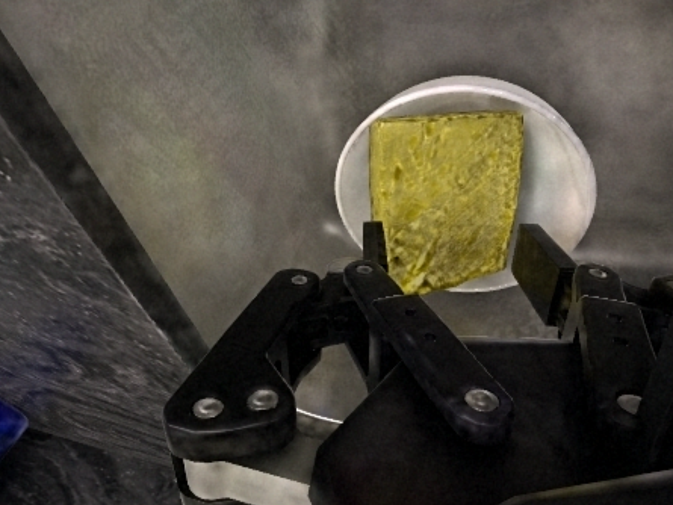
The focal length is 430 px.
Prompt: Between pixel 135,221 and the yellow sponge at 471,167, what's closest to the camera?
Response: pixel 135,221

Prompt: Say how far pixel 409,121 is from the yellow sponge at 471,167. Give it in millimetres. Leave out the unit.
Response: 40

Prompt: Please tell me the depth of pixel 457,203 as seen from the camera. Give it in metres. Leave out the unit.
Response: 0.204

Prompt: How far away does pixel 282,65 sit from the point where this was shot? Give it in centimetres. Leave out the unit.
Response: 21.8

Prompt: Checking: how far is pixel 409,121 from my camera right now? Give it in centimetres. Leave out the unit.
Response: 18.0

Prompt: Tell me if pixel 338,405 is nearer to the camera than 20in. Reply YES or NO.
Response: YES

